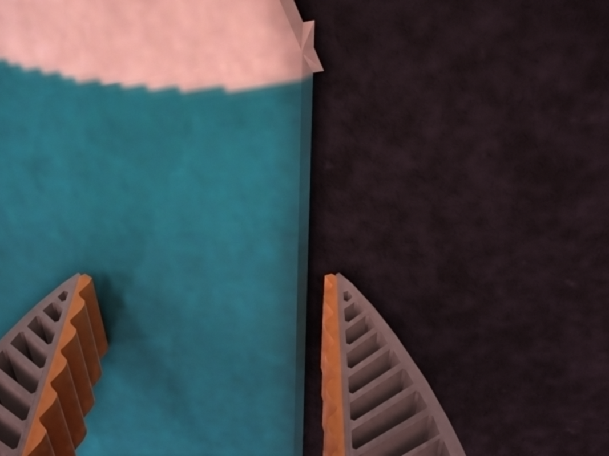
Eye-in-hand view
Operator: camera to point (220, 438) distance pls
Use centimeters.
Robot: Close to 12.4 cm.
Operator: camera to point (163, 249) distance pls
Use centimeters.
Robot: Close to 11.0 cm.
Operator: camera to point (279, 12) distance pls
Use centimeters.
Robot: Close to 9.2 cm.
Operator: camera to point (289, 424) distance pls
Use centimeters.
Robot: Close to 12.1 cm.
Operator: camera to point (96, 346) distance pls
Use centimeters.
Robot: Close to 11.5 cm.
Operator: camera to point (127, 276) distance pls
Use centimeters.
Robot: Close to 11.2 cm.
